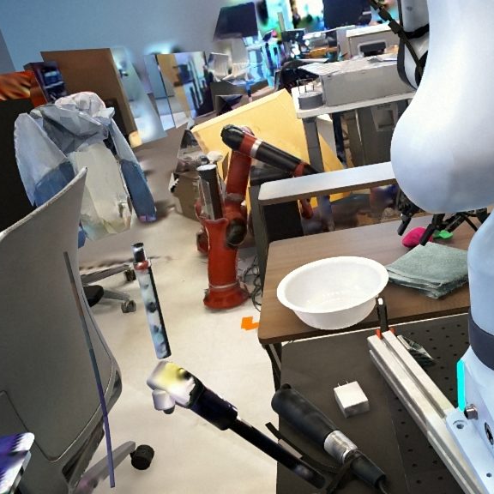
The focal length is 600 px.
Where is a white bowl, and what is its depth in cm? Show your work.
Pixel: (333, 297)
Opposite edges: (277, 292), (379, 292)
Size in the image = 379 - 277 = 102 px
Real size ~ 19.5 cm
Depth = focal length * real size / size in the image = 600 * 19.5 / 102 = 114.7 cm
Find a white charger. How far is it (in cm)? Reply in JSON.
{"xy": [346, 394], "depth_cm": 85.5}
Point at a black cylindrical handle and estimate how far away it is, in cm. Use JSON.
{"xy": [308, 414], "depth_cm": 80.1}
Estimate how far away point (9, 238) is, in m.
1.02
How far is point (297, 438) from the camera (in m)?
0.82
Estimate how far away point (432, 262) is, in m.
1.24
